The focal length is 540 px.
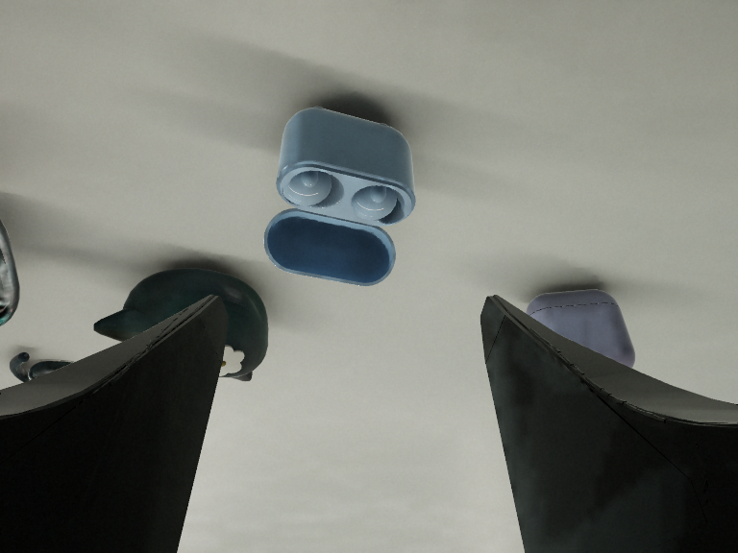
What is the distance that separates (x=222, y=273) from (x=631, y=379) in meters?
0.207

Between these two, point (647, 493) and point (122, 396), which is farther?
point (122, 396)

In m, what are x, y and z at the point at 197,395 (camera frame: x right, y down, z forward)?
(-0.041, 0.028, 0.128)

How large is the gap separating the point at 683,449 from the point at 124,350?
0.295 ft

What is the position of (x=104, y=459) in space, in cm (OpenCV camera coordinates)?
(-4.2, 2.9, 8.7)

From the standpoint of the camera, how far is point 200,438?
0.132 m

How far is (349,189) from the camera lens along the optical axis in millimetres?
170

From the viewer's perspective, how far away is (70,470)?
78 millimetres

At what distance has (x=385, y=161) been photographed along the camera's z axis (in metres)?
0.172

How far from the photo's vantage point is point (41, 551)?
0.072m

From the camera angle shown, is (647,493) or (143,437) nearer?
(647,493)

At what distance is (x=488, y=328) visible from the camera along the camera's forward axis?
0.143 metres

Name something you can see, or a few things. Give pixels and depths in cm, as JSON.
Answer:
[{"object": "blue earbud case", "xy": [320, 243], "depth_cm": 19.4}]

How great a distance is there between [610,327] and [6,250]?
262 millimetres

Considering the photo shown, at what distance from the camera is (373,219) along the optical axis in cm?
17.9

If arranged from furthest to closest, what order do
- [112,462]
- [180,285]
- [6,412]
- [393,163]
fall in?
[180,285] > [393,163] > [112,462] > [6,412]

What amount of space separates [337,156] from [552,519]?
0.114 meters

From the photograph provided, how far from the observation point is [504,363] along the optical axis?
0.129m
